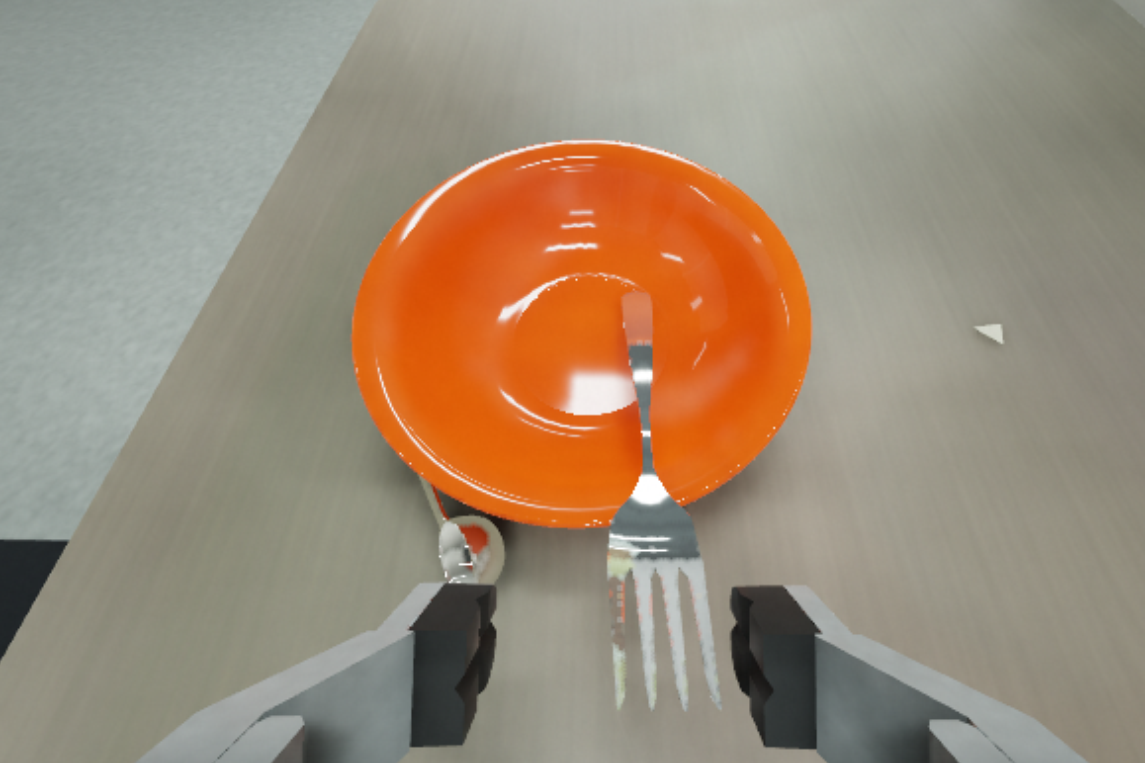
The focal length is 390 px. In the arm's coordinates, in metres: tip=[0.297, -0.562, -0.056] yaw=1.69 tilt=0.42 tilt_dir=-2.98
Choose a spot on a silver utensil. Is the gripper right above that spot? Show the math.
Silver utensil: pixel (651, 546)
Spot straight below the gripper: (613, 610)
Gap right in the picture ≈ 0.011 m
Gap up in the picture ≈ 0.013 m
Picture right, in the arm's axes = (cos(yaw), sin(yaw)) = (cos(1.69), sin(1.69)) = (-0.119, 0.993)
Picture up, in the arm's axes = (-sin(yaw), cos(yaw)) = (-0.993, -0.119)
Move = gap right × picture right + gap up × picture up = 0.011 × (-0.119, 0.993) + 0.013 × (-0.993, -0.119) = (-0.014, 0.009) m
New position = tip + move = (0.297, -0.562) + (-0.014, 0.009) = (0.283, -0.553) m
Length of the move = √((-0.014)² + 0.009²) = 0.017 m
Lined up (within 0.02 m)? 0.017 < 0.02, so yes
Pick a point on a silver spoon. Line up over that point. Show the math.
Silver spoon: pixel (481, 546)
Spot straight below the gripper: (613, 610)
Gap right in the picture ≈ -0.047 m
Gap up in the picture ≈ 0.013 m
Picture right, in the arm's axes = (cos(yaw), sin(yaw)) = (cos(1.69), sin(1.69)) = (-0.119, 0.993)
Picture up, in the arm's axes = (-sin(yaw), cos(yaw)) = (-0.993, -0.119)
Move = gap right × picture right + gap up × picture up = -0.047 × (-0.119, 0.993) + 0.013 × (-0.993, -0.119) = (-0.007, -0.048) m
New position = tip + move = (0.297, -0.562) + (-0.007, -0.048) = (0.290, -0.610) m
Length of the move = √((-0.007)² + (-0.048)²) = 0.049 m
Lined up already (within 0.02 m)? 0.049 ≥ 0.02, so no
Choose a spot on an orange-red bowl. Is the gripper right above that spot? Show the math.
Orange-red bowl: pixel (536, 285)
Spot straight below the gripper: (613, 610)
Gap right in the picture ≈ -0.041 m
Gap up in the picture ≈ 0.136 m
Picture right, in the arm's axes = (cos(yaw), sin(yaw)) = (cos(1.69), sin(1.69)) = (-0.119, 0.993)
Picture up, in the arm's axes = (-sin(yaw), cos(yaw)) = (-0.993, -0.119)
Move = gap right × picture right + gap up × picture up = -0.041 × (-0.119, 0.993) + 0.136 × (-0.993, -0.119) = (-0.130, -0.057) m
New position = tip + move = (0.297, -0.562) + (-0.130, -0.057) = (0.167, -0.619) m
Length of the move = √((-0.130)² + (-0.057)²) = 0.142 m
Lined up (within 0.02 m)? 0.142 ≥ 0.02, so no
